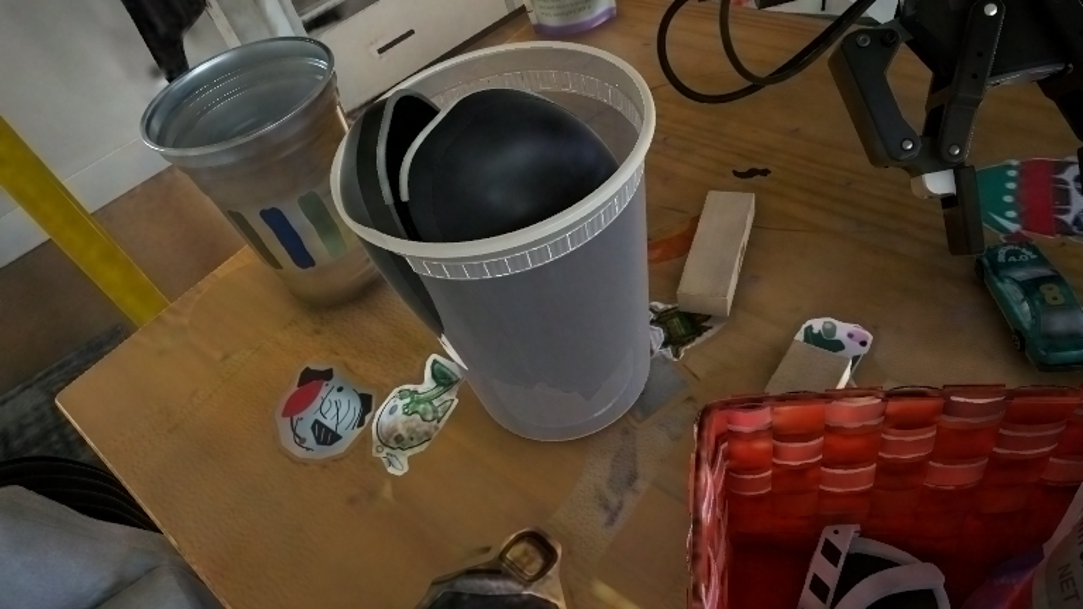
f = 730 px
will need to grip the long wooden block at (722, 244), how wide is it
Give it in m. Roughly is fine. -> That'd be about 0.03 m.
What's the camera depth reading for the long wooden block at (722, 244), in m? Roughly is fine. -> It's 0.37 m away.
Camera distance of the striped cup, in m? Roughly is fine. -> The striped cup sits about 0.40 m away.
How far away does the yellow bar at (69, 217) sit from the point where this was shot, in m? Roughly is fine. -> It's roughly 1.07 m from the lens.
